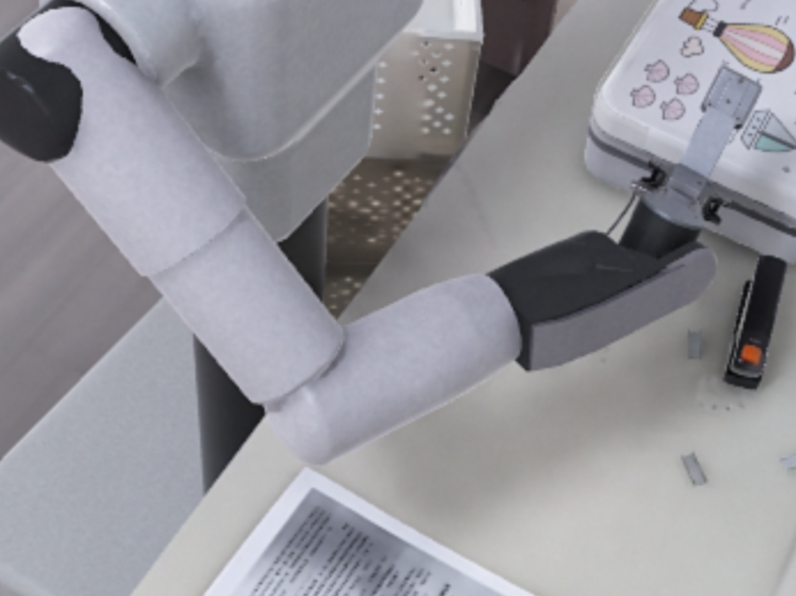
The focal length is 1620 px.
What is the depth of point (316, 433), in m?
1.156
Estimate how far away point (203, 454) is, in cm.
180.1
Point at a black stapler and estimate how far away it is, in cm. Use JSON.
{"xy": [762, 302], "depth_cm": 156.2}
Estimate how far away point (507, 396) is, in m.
1.525
